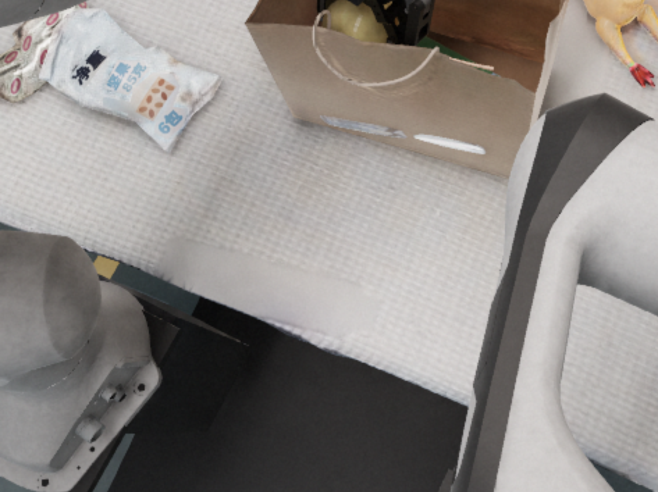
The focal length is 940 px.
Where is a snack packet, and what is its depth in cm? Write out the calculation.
Position in the image: (164, 100)
Opposite edges: (51, 34), (193, 115)
Apparent span = √((193 − 51)² + (115 − 34)²) = 163 px
Real span ≈ 19.9 cm
Depth = focal length × real span / apparent span = 940 × 19.9 / 163 = 114.8 cm
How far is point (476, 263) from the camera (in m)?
1.072
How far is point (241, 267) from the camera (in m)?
1.071
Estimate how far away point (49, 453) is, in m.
0.941
